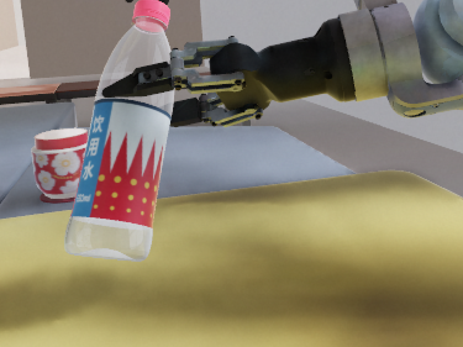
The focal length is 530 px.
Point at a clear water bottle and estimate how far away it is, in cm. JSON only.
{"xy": [95, 225], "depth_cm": 39.1}
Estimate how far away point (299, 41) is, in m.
0.431
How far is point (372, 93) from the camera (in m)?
0.421
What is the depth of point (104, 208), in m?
0.396
